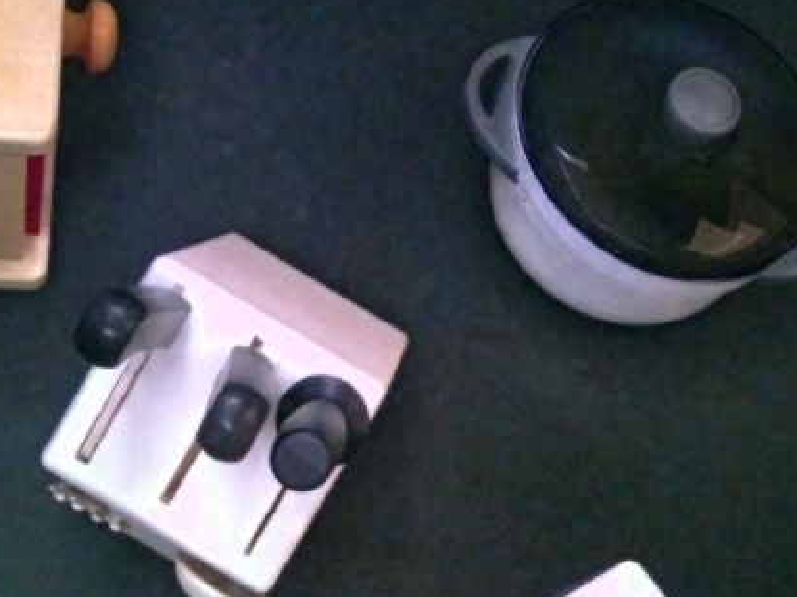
(1) What's the black pot lid near [700, 114]'s width? Answer in a sentence.
Solution: It's about 4.7 in across.
(2) I'd like the distance from the camera to the black pot lid near [700, 114]. Tell me briefly.
Solution: 19.0 in or so.
(3) Guess how far the sharpening steel near [323, 438] is from the lens. Answer in a sentence.
Solution: The camera is 12.2 in from the sharpening steel near [323, 438].
